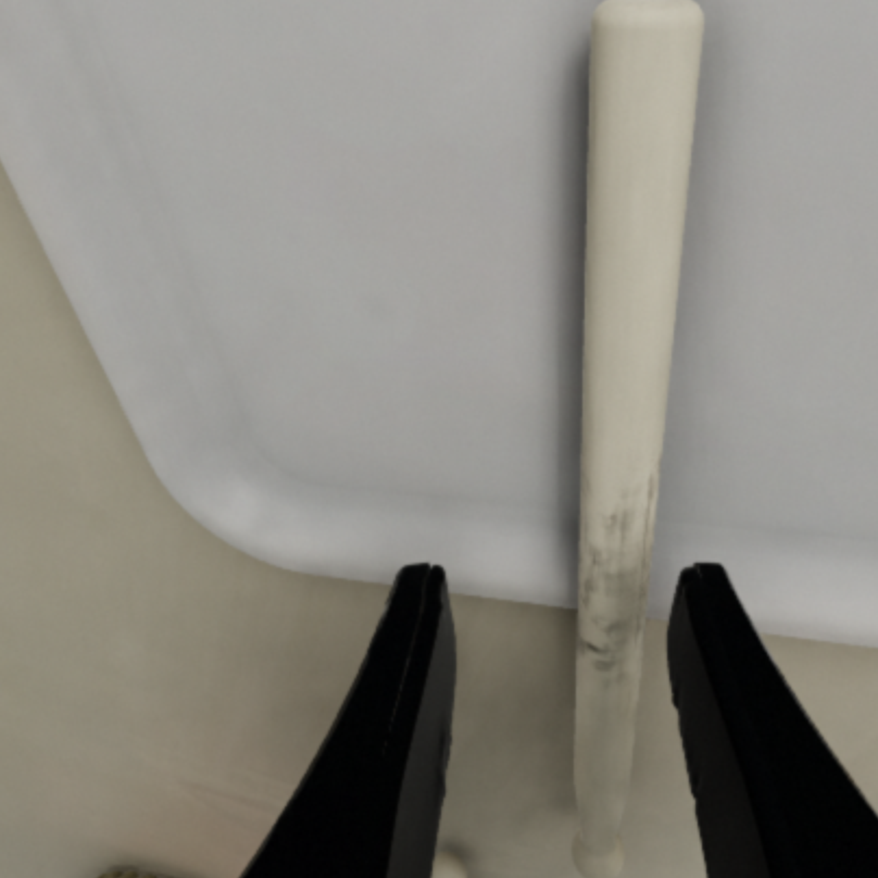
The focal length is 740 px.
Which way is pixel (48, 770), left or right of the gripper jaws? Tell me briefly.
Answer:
Pretty sure it's left.
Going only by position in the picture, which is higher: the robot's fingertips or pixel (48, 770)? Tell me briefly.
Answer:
In the picture, the robot's fingertips appear higher than pixel (48, 770).
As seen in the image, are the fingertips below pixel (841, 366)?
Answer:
Yes.
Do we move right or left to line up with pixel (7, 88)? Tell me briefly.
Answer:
Left.
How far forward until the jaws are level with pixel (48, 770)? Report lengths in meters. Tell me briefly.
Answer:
Pixel (48, 770) is 0.082 m ahead.
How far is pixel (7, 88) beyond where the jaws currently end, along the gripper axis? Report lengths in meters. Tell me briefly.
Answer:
Something like 0.063 m.
